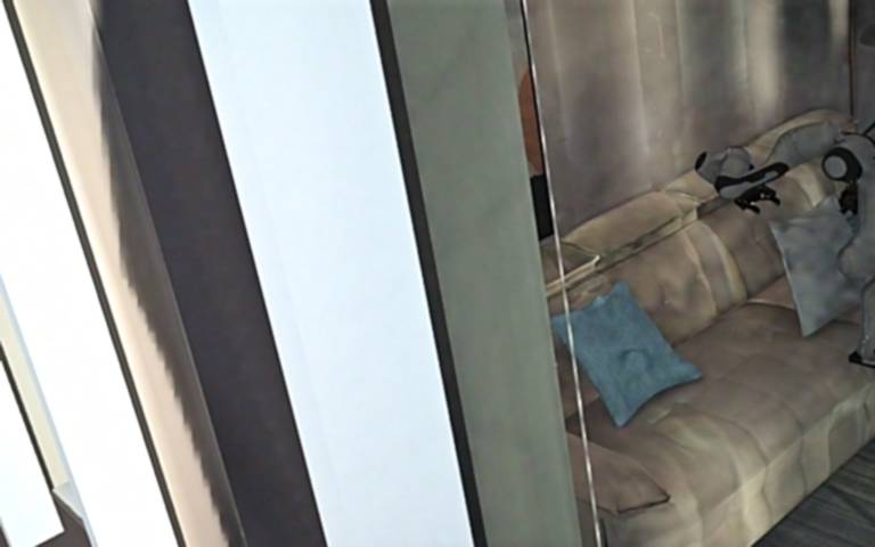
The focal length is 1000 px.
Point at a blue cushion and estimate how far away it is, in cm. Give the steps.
Location: (603, 343)
Opposite edges: (595, 297), (655, 393)
Span in pixels = √((655 − 595)² + (393 − 297)²) = 113 px
Physical span ≈ 37.9 cm
Depth = focal length × physical span / span in pixels = 1000 × 37.9 / 113 = 335.4 cm
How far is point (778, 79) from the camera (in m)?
4.479
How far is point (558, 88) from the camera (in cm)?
361.5
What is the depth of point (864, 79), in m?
4.944
